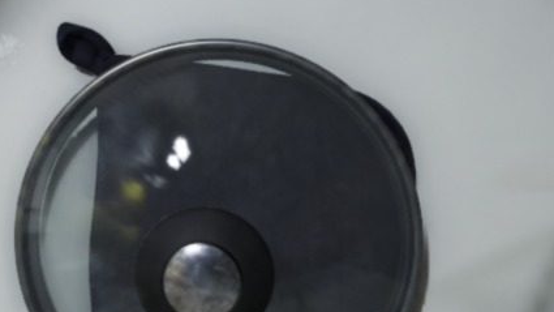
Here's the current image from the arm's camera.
From where the picture was taken, the black pot holder near 94,46 is about 24 centimeters away.
Of the point at 325,17 and the glass pot lid near 181,230, the one sitting further away is the point at 325,17.
The image puts the point at 373,105 at a depth of 26 centimeters.
In this photo, of the point at 183,256 and the point at 275,34, the one closer to the camera is the point at 183,256.
The camera sees the point at 137,30 at a depth of 25 centimeters.
From the look of it, the point at 459,217 is 28 centimeters from the camera.
